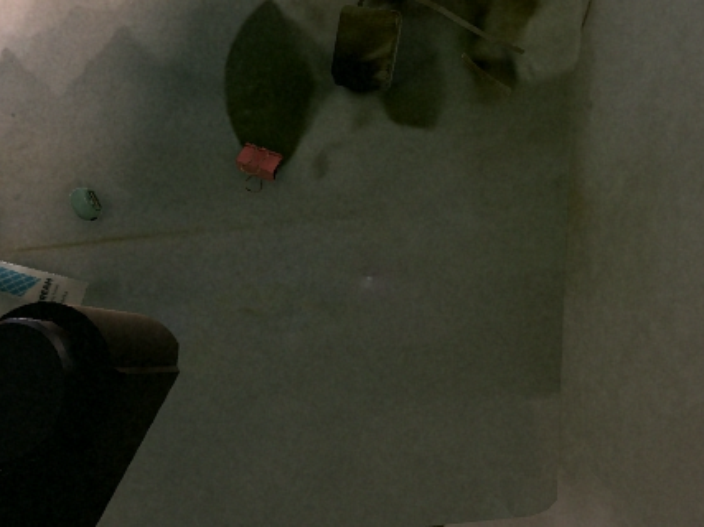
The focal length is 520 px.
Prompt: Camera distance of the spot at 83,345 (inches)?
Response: From the lens, the spot at 83,345 is about 12.0 inches away.

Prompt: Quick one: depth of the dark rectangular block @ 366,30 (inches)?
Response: From where the picture was taken, the dark rectangular block @ 366,30 is about 20.3 inches away.

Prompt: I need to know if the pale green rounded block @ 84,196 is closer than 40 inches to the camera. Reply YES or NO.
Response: YES

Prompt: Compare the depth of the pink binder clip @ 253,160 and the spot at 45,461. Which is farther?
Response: Between the pink binder clip @ 253,160 and the spot at 45,461, the more distant from the lens is the pink binder clip @ 253,160.

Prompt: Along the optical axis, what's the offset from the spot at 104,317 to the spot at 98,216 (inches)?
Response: The camera's distance to the spot at 98,216 is greater than its distance to the spot at 104,317 by 9.2 inches.

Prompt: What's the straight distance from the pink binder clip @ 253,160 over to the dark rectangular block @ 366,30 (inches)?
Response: The distance separating the pink binder clip @ 253,160 and the dark rectangular block @ 366,30 is roughly 6.9 inches.

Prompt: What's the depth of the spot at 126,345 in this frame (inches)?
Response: The camera is separated from the spot at 126,345 by 12.6 inches.

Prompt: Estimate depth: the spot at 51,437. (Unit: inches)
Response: The image puts the spot at 51,437 at a depth of 11.0 inches.

